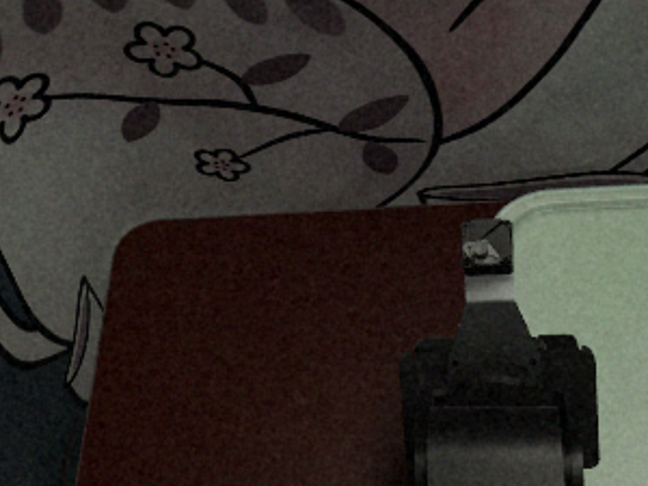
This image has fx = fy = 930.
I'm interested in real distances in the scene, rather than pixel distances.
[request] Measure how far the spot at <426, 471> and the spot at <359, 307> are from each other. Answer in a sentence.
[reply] The distance of the spot at <426, 471> from the spot at <359, 307> is about 389 mm.
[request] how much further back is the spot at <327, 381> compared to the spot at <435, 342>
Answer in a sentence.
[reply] The difference in camera distance, the spot at <327, 381> minus the spot at <435, 342>, is 237 mm.
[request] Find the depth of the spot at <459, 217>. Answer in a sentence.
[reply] The distance from the camera to the spot at <459, 217> is 848 mm.
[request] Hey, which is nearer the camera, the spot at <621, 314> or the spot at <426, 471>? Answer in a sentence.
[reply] From the camera's viewpoint, the closer of the spot at <621, 314> and the spot at <426, 471> is the spot at <426, 471>.
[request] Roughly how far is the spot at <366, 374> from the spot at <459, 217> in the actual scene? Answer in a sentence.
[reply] Measured point to point, the spot at <366, 374> and the spot at <459, 217> are 170 mm apart.
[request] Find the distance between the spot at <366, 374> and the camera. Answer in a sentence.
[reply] The estimated depth of the spot at <366, 374> from the camera is 781 mm.
